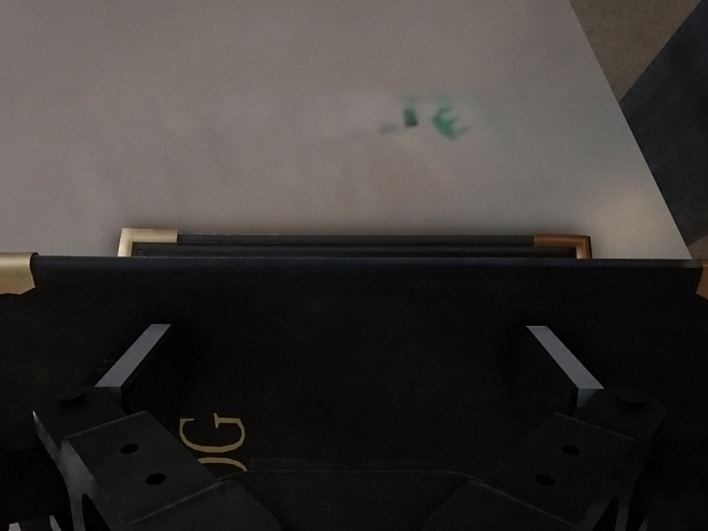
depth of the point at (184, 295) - 5.6 inches
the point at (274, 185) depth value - 11.0 inches
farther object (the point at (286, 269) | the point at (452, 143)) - the point at (452, 143)
